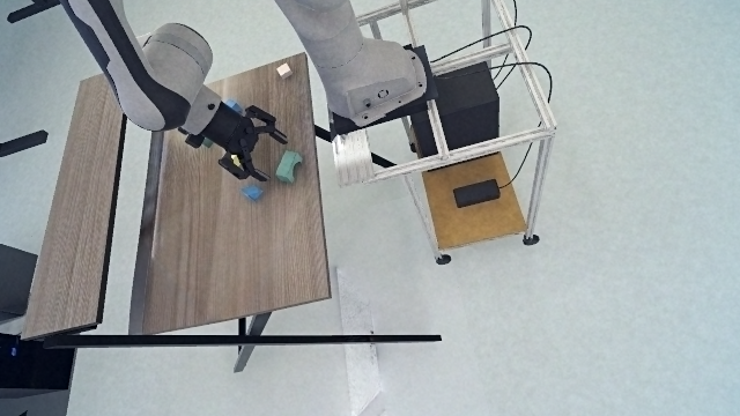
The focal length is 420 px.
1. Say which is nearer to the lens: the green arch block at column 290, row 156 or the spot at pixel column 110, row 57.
spot at pixel column 110, row 57
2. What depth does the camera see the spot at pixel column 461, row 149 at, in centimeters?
85
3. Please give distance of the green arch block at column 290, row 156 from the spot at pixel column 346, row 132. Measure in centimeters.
13
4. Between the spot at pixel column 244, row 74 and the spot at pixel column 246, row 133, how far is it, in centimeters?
34
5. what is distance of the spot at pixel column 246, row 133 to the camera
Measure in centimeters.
82
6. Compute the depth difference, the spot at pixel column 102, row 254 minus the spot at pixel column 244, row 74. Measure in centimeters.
-30
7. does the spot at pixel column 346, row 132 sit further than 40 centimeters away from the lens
yes
